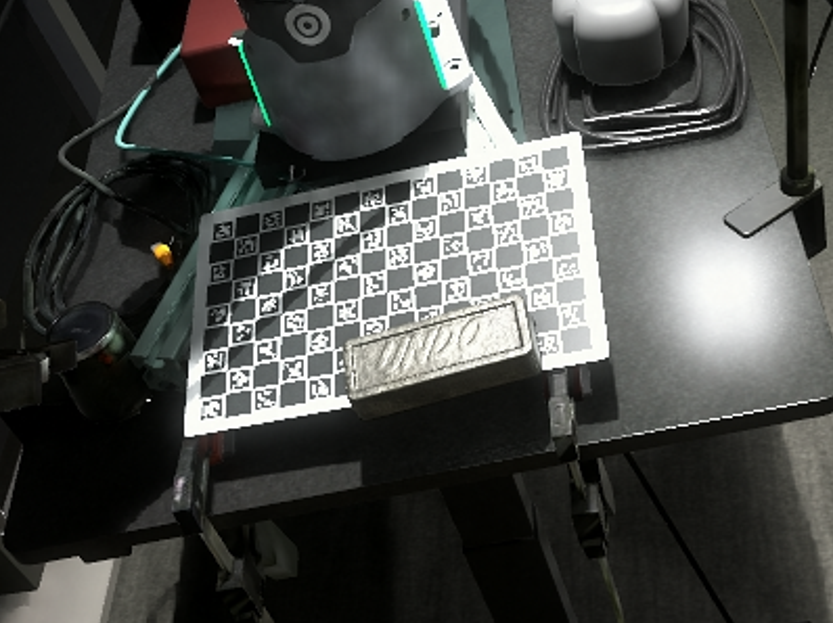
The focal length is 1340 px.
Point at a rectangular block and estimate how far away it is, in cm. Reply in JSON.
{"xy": [415, 352], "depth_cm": 88.1}
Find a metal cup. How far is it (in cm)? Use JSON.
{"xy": [120, 385], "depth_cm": 99.7}
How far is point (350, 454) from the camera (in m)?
0.938
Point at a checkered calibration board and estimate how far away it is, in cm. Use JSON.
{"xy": [499, 228], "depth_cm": 95.3}
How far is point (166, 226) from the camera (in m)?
1.157
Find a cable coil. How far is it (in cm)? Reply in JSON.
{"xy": [739, 76], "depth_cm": 109.5}
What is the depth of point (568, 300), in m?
0.905
